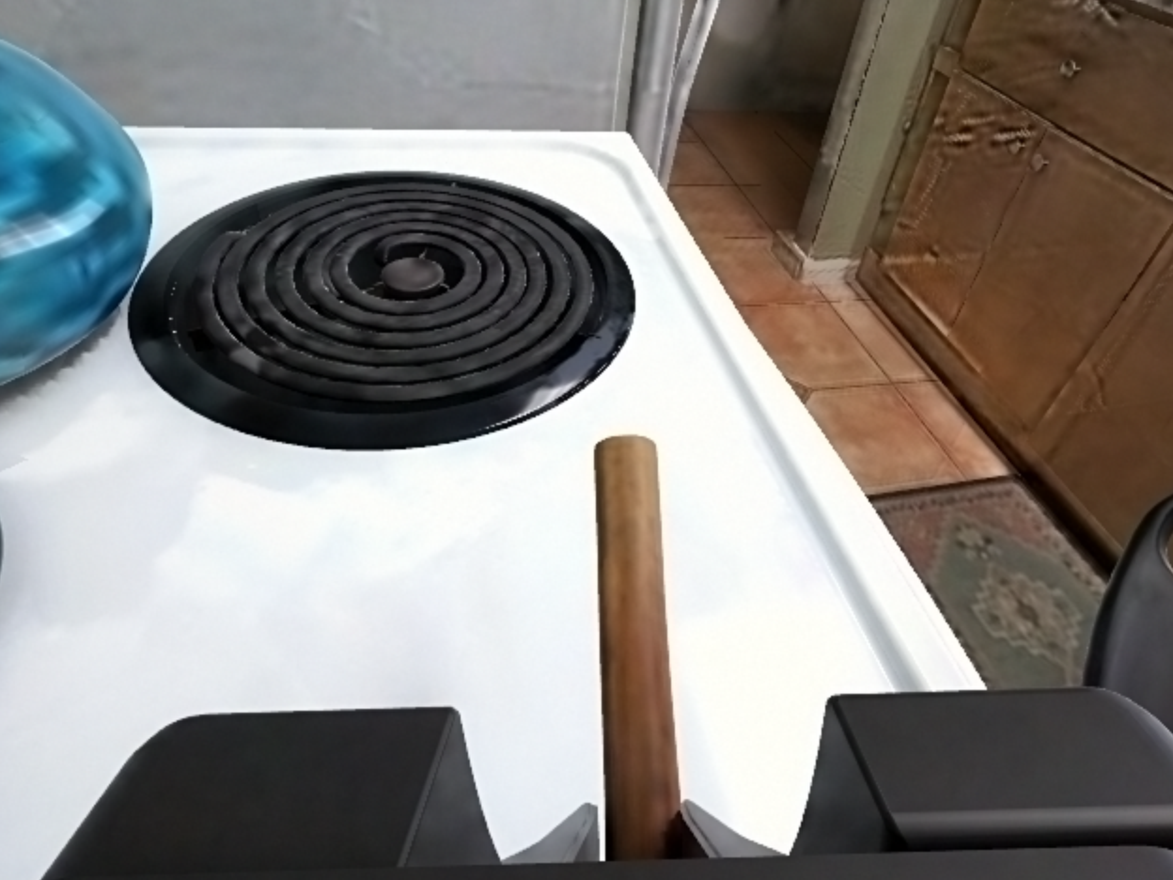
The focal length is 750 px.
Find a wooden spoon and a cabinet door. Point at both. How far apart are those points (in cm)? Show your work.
Wooden spoon: at (632, 583), depth ≈ 15.0 cm
Cabinet door: at (1059, 282), depth ≈ 148.4 cm
Gap in the image plane ≈ 90.0 cm
Depth gap = 148.4 - 15.0 = 133.4 cm
Total distance = √(gap in the image plane² + depth gap²) = √(90.0² + 133.4²) = 160.9 cm
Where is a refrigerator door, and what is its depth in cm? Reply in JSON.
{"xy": [658, 44], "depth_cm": 75.3}
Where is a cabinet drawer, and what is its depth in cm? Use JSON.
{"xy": [1166, 85], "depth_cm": 125.6}
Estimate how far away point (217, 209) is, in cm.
42.3
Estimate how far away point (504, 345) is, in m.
0.348
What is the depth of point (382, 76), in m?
0.708
